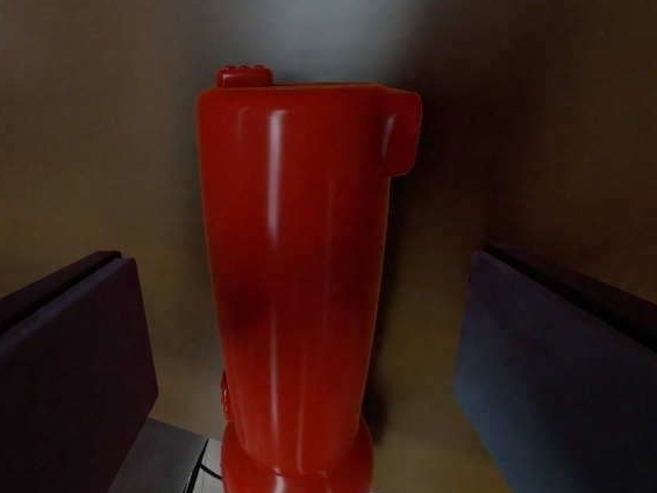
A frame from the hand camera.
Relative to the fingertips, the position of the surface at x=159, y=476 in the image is lower.
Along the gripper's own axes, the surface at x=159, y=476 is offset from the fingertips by 9 centimeters to the left, 18 centimeters down and 13 centimeters forward.
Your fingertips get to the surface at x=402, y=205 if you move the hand 2 centimeters to the right, 2 centimeters up and 3 centimeters forward.
